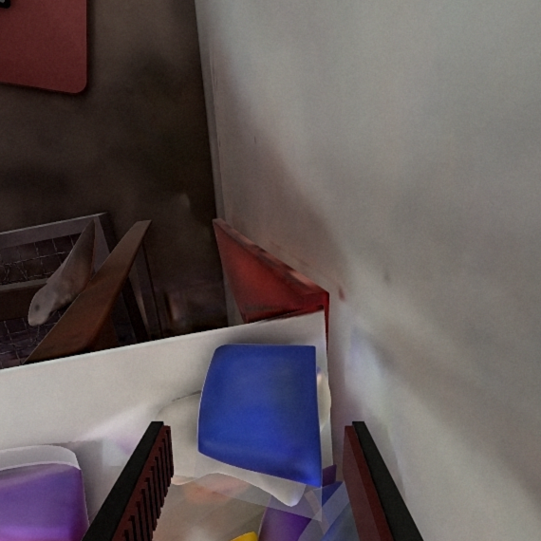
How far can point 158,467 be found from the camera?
0.115 m

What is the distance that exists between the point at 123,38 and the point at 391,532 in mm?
967

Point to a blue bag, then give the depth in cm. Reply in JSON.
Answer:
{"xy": [281, 436], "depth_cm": 14.3}

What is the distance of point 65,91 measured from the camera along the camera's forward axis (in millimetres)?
733

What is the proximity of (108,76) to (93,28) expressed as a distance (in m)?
0.096

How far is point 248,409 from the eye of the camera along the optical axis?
0.481ft

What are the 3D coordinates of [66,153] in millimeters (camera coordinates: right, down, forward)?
(-475, -274, 785)

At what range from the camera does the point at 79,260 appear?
34.0 centimetres

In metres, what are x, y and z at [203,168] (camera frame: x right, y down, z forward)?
(-0.173, -0.263, 0.871)

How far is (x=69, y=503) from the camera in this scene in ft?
0.511

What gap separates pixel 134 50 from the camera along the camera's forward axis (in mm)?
771

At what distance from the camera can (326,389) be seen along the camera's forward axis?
16.9 centimetres

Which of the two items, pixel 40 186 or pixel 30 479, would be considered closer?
pixel 30 479

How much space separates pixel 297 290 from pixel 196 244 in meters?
0.744

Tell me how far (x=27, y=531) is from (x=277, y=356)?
5.27 inches

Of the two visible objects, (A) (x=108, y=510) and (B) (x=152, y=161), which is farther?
(B) (x=152, y=161)

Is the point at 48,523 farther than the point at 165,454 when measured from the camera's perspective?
Yes

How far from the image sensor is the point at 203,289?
0.947 metres
